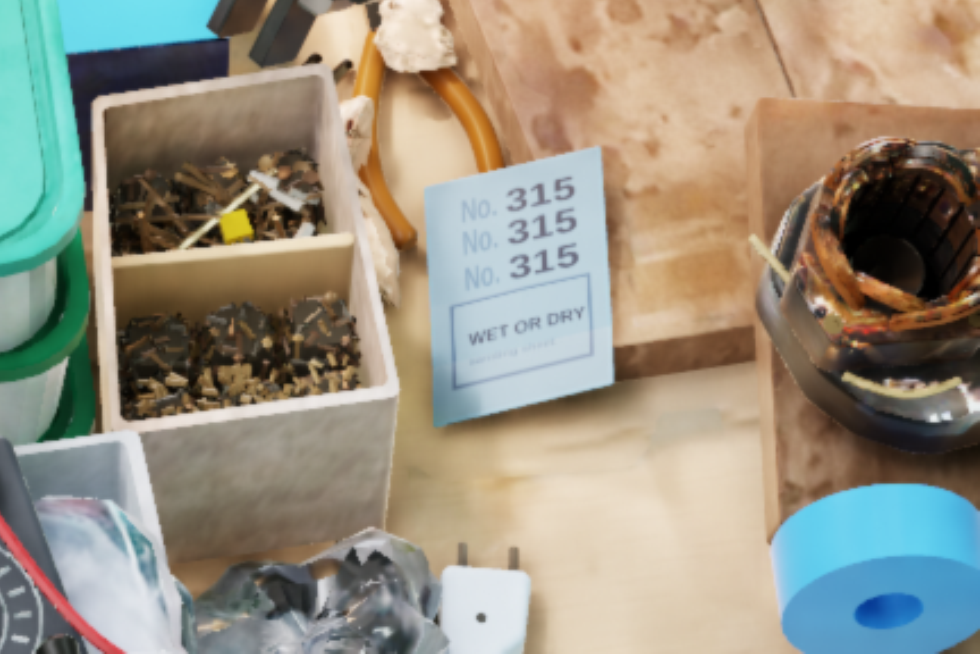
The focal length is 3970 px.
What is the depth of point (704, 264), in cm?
145.3
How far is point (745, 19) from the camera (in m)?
1.526
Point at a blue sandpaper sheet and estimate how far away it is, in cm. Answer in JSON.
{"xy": [491, 244], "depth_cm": 146.5}
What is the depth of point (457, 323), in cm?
145.3
